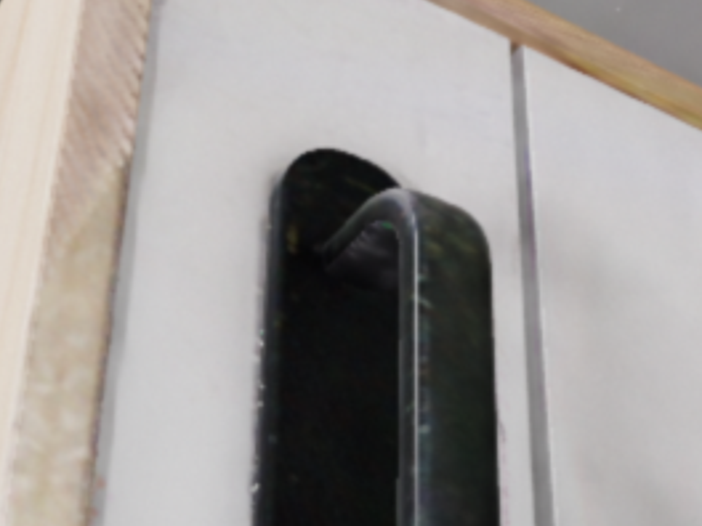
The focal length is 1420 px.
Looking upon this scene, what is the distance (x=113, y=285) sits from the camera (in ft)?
0.72

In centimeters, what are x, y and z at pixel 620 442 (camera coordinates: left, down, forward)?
(-5.1, 3.4, 26.4)

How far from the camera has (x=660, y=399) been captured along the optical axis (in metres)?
0.28

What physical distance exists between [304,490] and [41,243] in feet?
0.18

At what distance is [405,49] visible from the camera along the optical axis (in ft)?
0.94

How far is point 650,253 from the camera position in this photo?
0.30 meters

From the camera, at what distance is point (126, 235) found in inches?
9.00

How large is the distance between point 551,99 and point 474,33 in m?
0.02

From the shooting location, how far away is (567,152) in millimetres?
301

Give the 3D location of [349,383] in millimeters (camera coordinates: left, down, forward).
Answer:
(0, 20, 230)

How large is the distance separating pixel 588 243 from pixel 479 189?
2.7 cm

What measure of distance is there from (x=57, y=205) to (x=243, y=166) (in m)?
0.04

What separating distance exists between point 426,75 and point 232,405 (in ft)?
0.31

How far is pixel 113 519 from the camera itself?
201 millimetres

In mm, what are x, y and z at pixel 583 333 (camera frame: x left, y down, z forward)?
(-45, 14, 274)

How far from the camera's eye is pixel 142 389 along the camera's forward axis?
215 millimetres

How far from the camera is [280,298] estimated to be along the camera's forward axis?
0.23 meters
